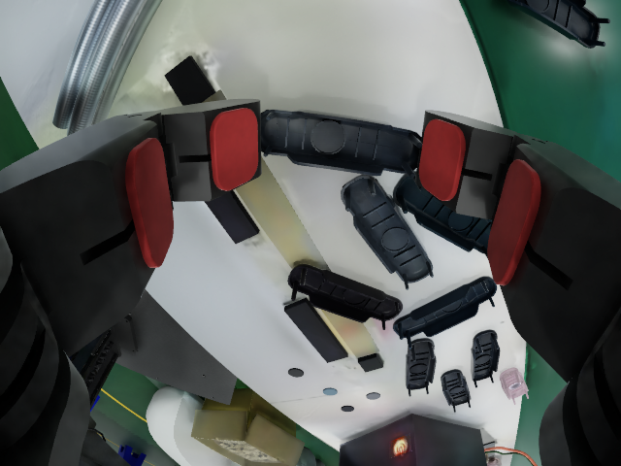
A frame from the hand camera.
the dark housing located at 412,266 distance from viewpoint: 8.3 inches
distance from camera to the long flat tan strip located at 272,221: 8.0 inches
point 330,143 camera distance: 6.4 inches
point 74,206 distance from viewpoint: 2.0 inches
